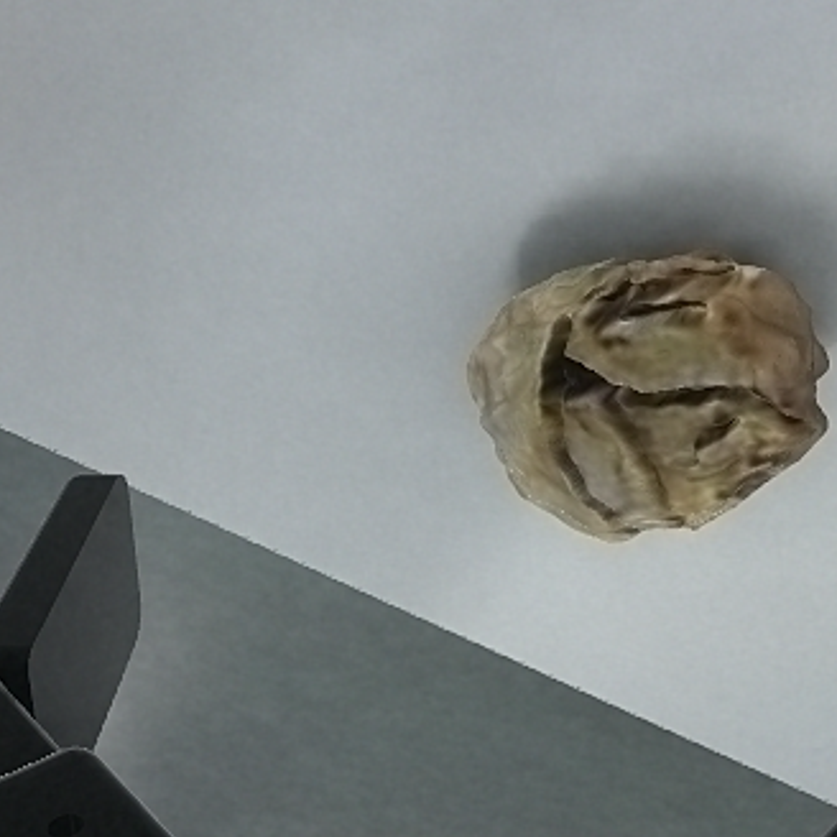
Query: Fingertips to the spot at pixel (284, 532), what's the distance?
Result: Distance is 24.7 centimeters.
